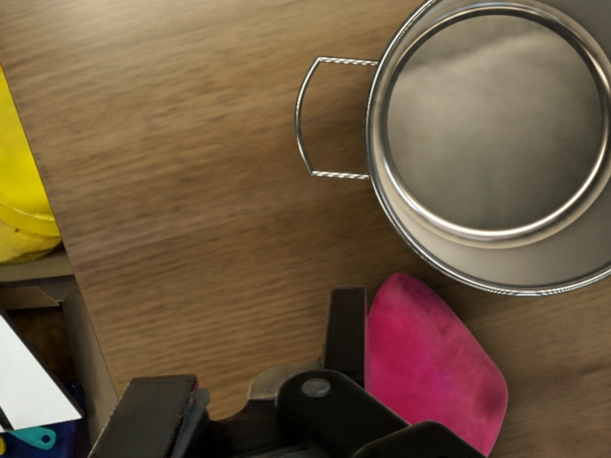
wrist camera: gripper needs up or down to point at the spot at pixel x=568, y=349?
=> down
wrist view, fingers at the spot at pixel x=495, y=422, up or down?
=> down
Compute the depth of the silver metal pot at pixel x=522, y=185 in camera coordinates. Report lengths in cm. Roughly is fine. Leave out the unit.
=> 29
